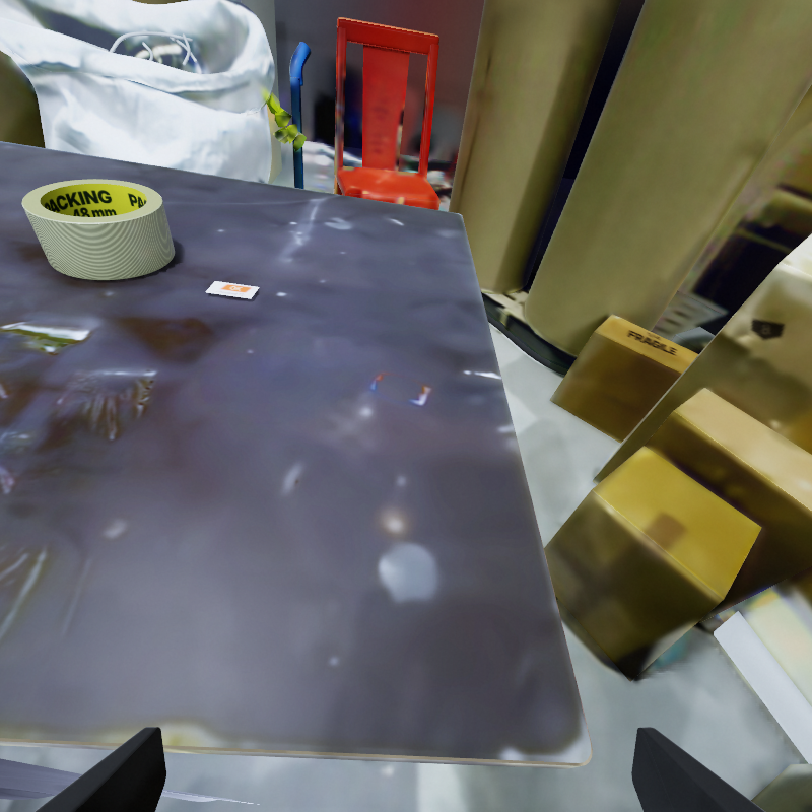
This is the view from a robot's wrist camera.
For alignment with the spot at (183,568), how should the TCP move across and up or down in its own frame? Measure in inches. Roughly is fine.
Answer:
left 4 inches, down 1 inch
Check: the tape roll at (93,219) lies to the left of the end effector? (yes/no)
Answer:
yes
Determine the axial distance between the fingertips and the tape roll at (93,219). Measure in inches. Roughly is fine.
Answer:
11 inches
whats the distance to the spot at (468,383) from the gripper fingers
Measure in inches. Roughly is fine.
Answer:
10 inches
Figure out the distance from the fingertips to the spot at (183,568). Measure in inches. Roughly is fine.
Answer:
6 inches
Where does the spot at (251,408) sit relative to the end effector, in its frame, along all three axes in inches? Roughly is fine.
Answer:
left 4 inches, up 1 inch and forward 8 inches
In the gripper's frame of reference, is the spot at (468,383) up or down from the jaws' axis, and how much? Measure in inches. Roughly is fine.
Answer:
up 2 inches
